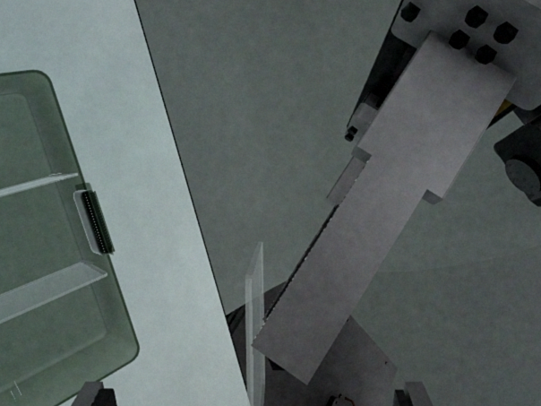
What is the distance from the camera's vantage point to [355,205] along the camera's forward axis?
0.285ft

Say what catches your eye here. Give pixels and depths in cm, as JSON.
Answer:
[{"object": "clear short divider", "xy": [252, 268], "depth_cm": 9.6}]

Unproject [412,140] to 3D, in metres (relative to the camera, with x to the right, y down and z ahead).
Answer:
(0.030, -0.013, 0.088)

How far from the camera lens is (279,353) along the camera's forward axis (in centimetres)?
8.4

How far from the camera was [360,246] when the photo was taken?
86 millimetres

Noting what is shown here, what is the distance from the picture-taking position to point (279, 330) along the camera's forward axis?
0.085m

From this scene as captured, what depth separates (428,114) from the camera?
89mm

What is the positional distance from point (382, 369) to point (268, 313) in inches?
41.95

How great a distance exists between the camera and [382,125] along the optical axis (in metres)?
0.089

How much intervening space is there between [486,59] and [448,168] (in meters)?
0.025

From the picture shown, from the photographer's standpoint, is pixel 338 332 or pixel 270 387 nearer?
pixel 338 332

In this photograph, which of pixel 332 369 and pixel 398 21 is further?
pixel 332 369

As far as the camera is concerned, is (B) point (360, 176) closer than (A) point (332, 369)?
Yes

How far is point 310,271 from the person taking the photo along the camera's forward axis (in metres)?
0.086

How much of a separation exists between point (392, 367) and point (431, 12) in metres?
1.166

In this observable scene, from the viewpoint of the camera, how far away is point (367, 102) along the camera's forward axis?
0.156 metres

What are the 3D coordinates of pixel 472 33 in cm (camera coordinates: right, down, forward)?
(4.2, -3.5, 8.5)

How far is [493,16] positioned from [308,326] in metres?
0.070
